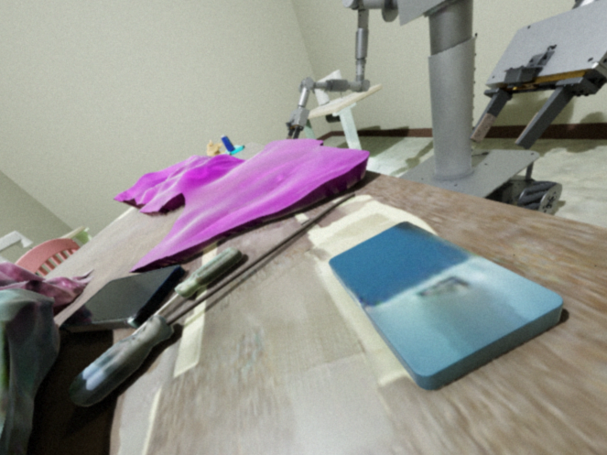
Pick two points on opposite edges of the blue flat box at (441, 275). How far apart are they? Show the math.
Physical size ≈ 9.1 cm
Edge pixels: (414, 224), (488, 360)
Apparent size = sqrt((488 - 414)^2 + (360 - 224)^2) = 155 px
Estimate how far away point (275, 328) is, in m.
0.155
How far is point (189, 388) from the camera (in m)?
0.143
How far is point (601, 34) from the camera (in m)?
0.250
